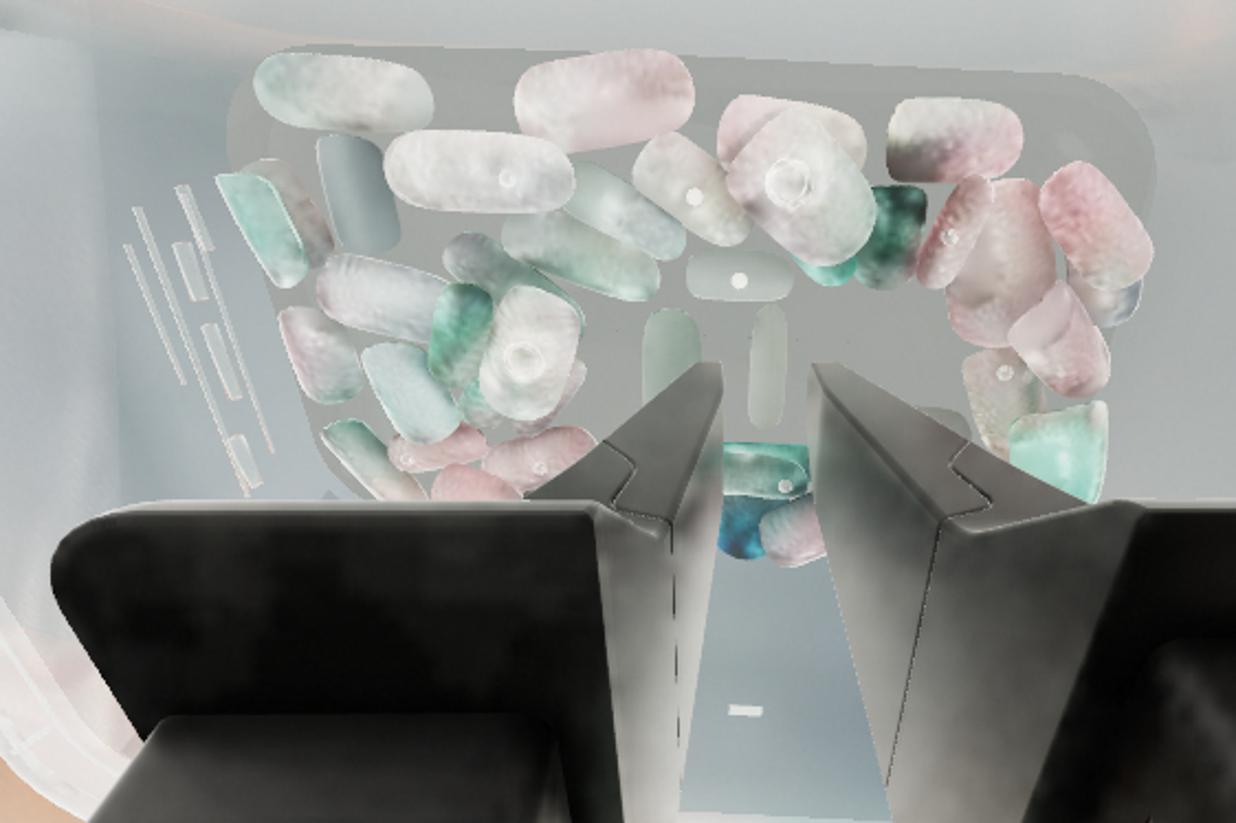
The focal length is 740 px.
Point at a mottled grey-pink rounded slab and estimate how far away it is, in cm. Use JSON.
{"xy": [931, 126], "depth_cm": 9.8}
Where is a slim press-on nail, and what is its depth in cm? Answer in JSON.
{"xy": [773, 368], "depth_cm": 11.8}
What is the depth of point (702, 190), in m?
0.103
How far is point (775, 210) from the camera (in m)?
0.101
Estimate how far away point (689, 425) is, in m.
0.082
